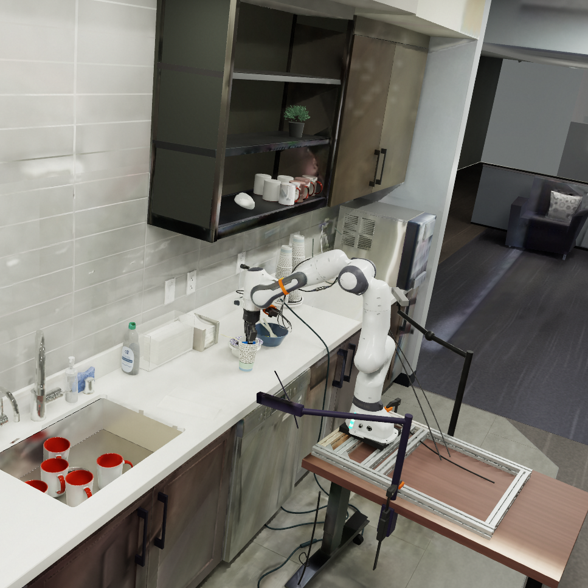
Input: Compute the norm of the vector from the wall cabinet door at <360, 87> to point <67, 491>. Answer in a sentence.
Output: The distance separating the wall cabinet door at <360, 87> and point <67, 491> is roughly 2.39 metres.
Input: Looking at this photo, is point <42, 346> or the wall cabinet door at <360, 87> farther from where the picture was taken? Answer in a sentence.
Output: Comparing point <42, 346> with the wall cabinet door at <360, 87>, the object at greater depth is the wall cabinet door at <360, 87>.
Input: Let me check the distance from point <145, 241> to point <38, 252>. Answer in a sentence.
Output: From point <145, 241> to point <38, 252> it is 0.57 metres.
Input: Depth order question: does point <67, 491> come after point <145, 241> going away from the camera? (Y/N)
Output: N
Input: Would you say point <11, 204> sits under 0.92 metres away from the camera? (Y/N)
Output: N
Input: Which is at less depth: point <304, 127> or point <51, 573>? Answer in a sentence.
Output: Between point <304, 127> and point <51, 573>, the one closer to the camera is point <51, 573>.
